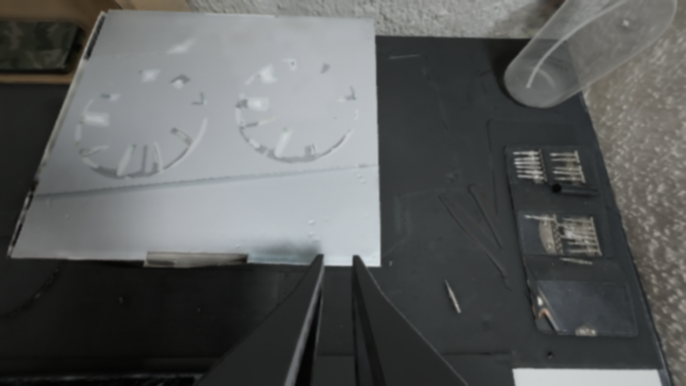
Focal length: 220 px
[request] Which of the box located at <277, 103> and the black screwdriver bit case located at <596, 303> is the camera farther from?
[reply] the black screwdriver bit case
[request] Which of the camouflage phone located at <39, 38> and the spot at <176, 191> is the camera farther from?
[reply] the camouflage phone located at <39, 38>
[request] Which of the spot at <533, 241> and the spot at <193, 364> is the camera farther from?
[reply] the spot at <533, 241>
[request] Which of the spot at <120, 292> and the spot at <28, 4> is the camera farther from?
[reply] the spot at <28, 4>
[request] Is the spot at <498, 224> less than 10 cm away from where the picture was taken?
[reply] nope
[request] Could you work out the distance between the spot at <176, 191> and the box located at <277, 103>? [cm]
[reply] ~9.2 cm
